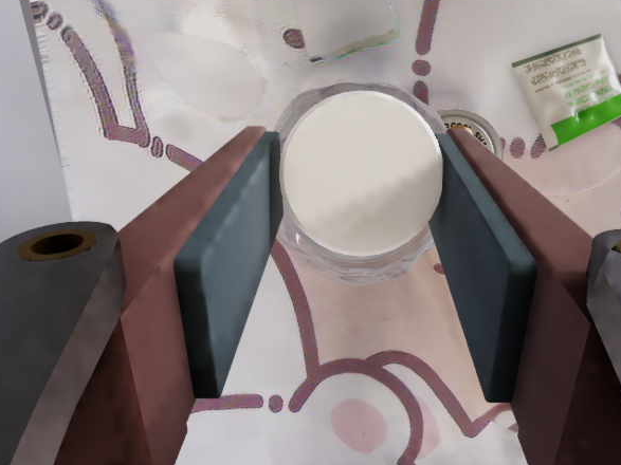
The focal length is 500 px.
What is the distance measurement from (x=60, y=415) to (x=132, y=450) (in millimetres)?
21

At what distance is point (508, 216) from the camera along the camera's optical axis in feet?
0.201

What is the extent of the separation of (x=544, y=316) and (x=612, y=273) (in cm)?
1.3

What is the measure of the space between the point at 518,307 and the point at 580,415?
0.013 metres

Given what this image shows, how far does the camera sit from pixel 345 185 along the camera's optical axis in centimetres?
9.2

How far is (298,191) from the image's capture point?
93 millimetres

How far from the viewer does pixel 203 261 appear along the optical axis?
0.054 metres

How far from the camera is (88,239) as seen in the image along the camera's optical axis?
0.148 ft

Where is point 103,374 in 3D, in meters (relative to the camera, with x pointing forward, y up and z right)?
(0.044, -0.012, -0.017)

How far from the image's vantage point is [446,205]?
3.40 inches

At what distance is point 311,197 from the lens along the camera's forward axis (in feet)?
0.305

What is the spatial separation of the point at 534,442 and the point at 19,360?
0.048 metres

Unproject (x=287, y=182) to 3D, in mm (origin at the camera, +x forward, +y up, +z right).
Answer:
(93, 9, -3)

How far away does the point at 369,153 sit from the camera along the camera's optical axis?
9.1 centimetres
